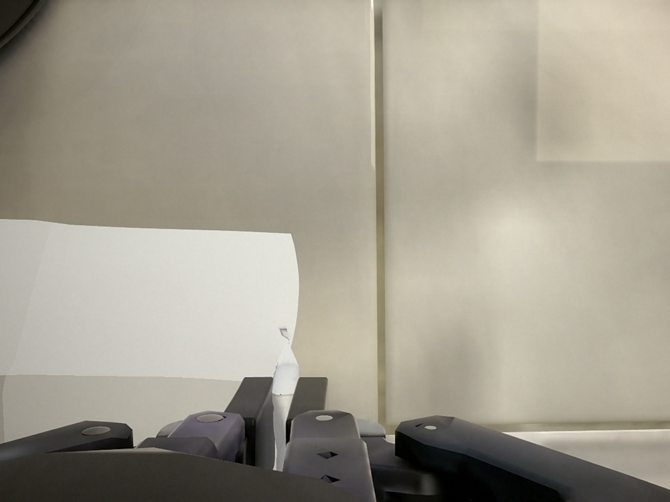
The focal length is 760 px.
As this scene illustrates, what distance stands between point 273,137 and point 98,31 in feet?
0.218

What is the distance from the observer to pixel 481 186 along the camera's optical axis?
0.253m

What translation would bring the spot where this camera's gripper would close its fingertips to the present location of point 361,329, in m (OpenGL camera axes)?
(0.020, 0.014, -0.077)

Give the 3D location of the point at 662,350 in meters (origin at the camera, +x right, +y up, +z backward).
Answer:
(0.112, -0.034, -0.258)

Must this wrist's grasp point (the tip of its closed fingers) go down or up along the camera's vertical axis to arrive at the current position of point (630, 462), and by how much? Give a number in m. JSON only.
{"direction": "down", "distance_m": 0.033}

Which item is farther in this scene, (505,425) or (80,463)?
(505,425)

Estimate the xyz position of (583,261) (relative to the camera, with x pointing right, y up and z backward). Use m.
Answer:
(0.084, -0.004, -0.255)

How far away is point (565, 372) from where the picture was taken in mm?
258

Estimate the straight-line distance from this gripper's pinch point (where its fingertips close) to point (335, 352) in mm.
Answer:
79

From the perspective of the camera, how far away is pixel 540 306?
25.6 centimetres

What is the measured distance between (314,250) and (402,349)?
0.147ft

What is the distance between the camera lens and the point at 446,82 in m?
0.251

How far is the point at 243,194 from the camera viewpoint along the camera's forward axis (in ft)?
0.830

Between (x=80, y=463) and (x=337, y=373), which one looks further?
(x=337, y=373)

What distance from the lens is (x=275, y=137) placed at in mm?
252

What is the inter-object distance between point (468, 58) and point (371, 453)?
15.9 cm

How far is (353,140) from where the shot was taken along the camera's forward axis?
25.2 centimetres

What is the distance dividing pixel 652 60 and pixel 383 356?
0.133 metres

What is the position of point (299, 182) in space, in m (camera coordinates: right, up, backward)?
(-0.012, 0.023, -0.253)

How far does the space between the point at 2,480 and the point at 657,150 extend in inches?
9.86

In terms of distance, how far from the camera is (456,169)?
25.3 centimetres

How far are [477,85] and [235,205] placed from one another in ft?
0.294

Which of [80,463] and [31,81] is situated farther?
[31,81]

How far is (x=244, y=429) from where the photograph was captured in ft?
0.446

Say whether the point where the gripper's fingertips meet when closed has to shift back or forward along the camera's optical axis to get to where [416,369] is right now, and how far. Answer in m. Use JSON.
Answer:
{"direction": "forward", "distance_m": 0.078}
